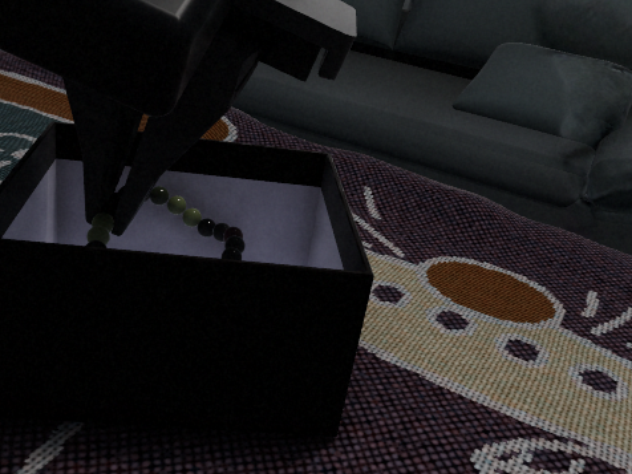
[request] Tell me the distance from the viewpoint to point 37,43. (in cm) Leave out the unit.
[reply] 11.3
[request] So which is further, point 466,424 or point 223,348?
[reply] point 466,424
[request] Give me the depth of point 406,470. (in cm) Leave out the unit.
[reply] 21.2
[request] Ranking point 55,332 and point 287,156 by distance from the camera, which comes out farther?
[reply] point 287,156
